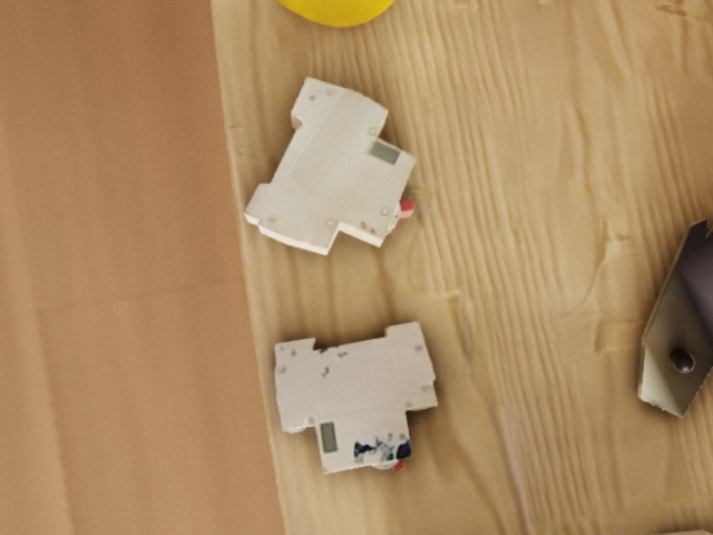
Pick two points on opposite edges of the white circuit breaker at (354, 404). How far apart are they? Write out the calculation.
Actual size ≈ 7.7 cm
Edges: (279, 416), (435, 392)
Size in the image = √((435 − 279)² + (416 − 392)²) = 158 px
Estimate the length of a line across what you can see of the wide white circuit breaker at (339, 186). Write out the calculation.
Actual size ≈ 7.8 cm
Edges: (310, 250), (378, 103)
Size in the image = √((378 − 310)² + (250 − 103)²) = 162 px
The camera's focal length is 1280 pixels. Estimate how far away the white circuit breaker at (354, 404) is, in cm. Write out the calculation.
Distance from the camera = focal length × actual size ÷ size in the image = 1280 × 7.7 ÷ 158 = 62.4 cm
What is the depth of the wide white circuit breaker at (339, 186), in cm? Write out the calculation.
Distance from the camera = focal length × actual size ÷ size in the image = 1280 × 7.8 ÷ 162 = 61.6 cm
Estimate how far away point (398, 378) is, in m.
0.624
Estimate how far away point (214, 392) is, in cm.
106.6
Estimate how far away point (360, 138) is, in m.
0.616
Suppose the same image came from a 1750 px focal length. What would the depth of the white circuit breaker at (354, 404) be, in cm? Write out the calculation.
Distance from the camera = focal length × actual size ÷ size in the image = 1750 × 7.7 ÷ 158 = 85.3 cm
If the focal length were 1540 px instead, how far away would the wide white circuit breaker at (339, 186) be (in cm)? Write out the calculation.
Distance from the camera = focal length × actual size ÷ size in the image = 1540 × 7.8 ÷ 162 = 74.1 cm
